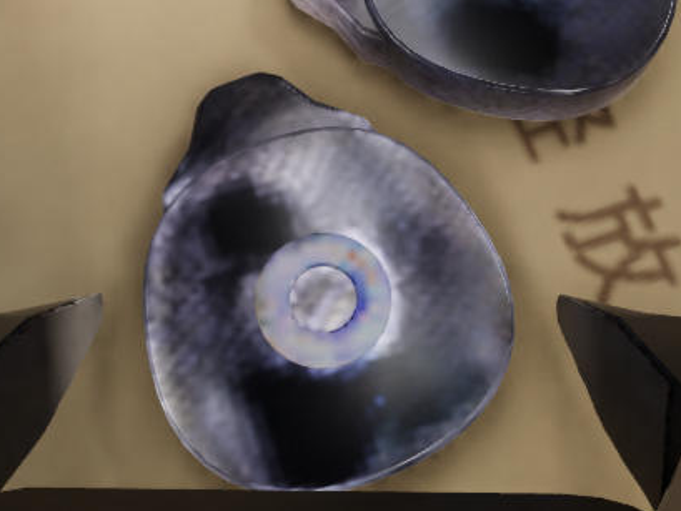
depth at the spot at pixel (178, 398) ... 16 cm
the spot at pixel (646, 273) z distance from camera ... 18 cm
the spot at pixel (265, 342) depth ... 16 cm
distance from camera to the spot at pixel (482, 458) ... 17 cm
